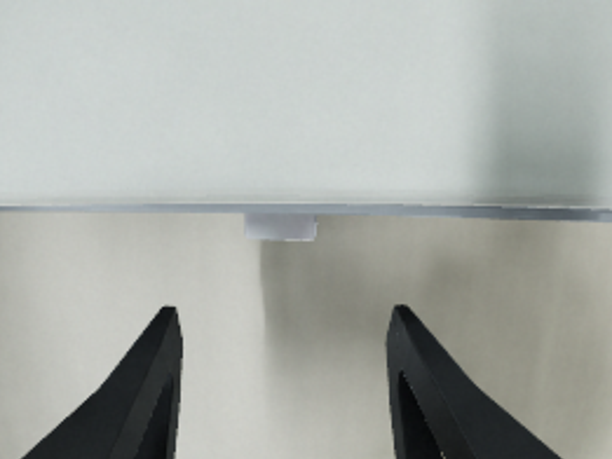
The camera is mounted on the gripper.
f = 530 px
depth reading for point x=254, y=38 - 0.08 m
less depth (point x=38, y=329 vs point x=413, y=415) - point x=413, y=415
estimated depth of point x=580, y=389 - 0.18 m
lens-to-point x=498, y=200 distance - 0.09 m
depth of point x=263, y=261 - 0.16 m
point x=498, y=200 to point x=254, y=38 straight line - 0.05 m
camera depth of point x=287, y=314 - 0.17 m
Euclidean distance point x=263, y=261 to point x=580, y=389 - 0.13 m
